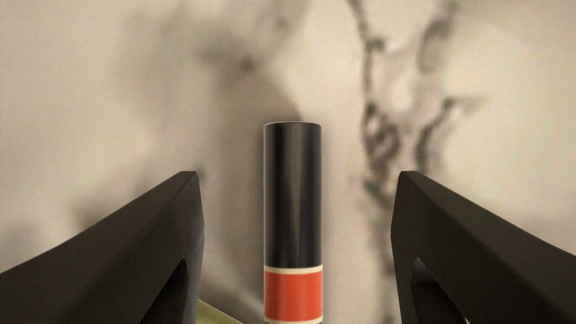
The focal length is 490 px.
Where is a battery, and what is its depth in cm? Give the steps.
Pixel: (291, 158)
Edges: (263, 222), (322, 222)
Apparent size = 322 - 263 = 59 px
Physical size: about 1.4 cm
Distance from the camera = focal length * physical size / apparent size = 490 * 1.4 / 59 = 11.6 cm
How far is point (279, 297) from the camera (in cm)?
11.1
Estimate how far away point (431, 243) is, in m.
0.063
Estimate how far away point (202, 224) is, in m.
0.085
